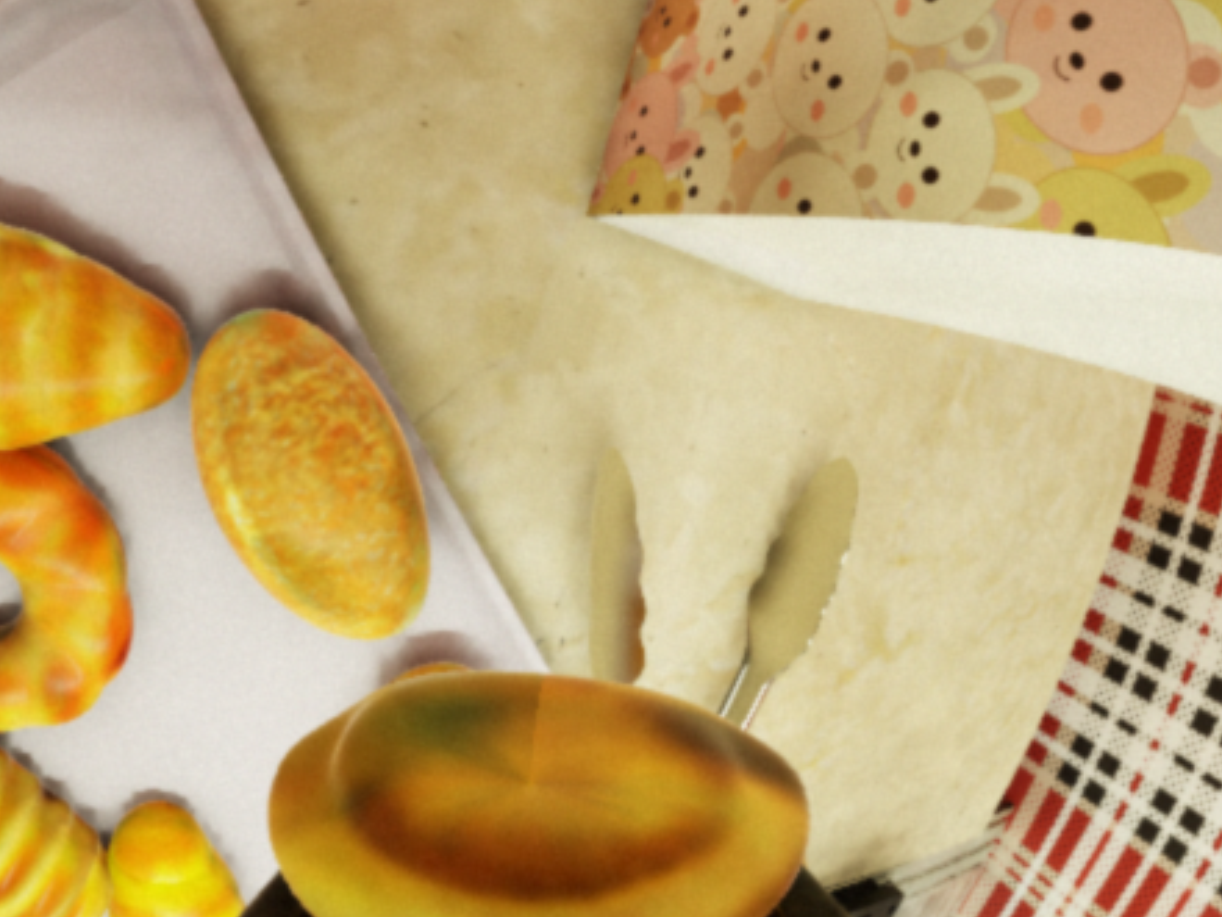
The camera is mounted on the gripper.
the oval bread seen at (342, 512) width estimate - 6.2 centimeters
